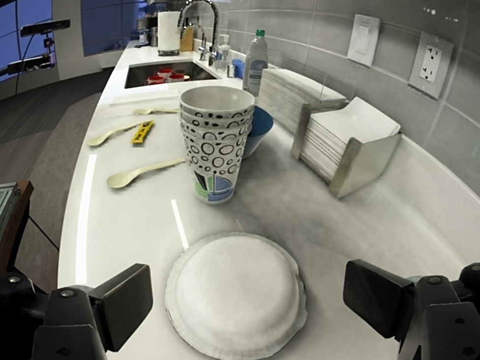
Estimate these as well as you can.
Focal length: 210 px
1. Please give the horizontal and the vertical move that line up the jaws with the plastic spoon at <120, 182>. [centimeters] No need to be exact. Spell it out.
left twenty centimetres / up five centimetres
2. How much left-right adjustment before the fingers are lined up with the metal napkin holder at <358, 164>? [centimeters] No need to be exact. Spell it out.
right eighteen centimetres
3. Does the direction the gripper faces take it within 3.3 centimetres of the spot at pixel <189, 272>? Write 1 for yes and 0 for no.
0
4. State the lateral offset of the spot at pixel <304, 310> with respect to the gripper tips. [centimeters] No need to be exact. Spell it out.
right six centimetres
